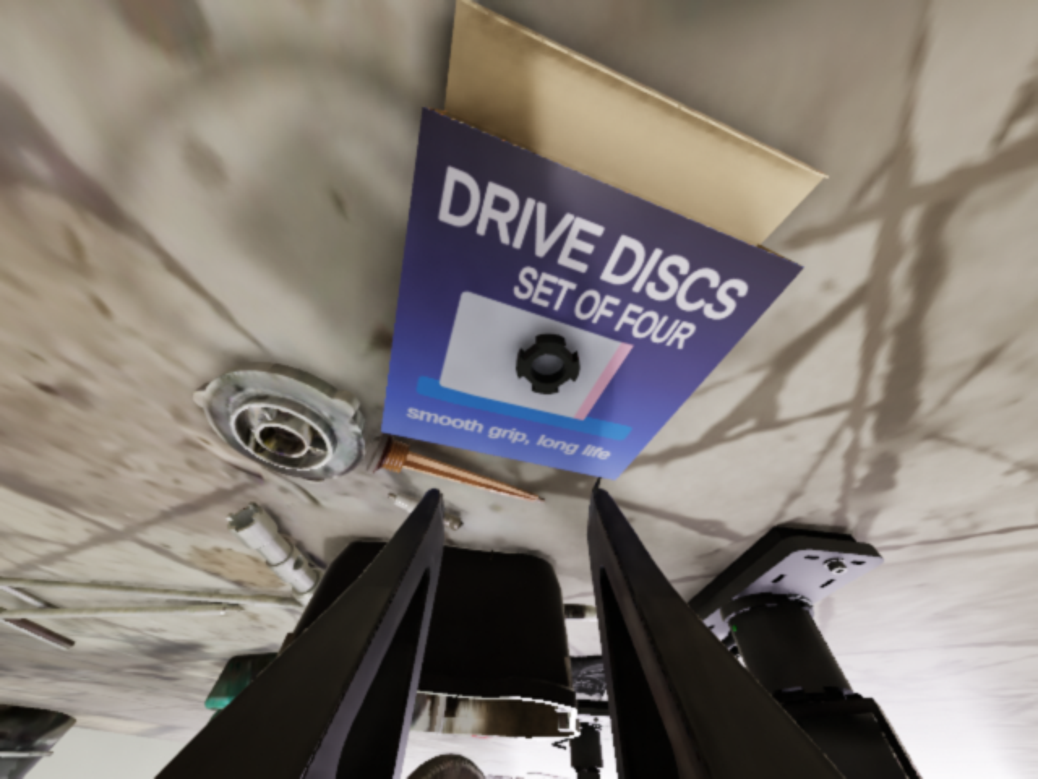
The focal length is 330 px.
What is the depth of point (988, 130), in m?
0.110
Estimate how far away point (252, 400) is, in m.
0.178
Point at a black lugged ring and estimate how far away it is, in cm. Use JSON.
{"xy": [524, 364], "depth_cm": 13.0}
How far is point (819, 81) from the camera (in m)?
0.104
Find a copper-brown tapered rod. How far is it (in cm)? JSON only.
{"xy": [381, 456], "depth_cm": 18.6}
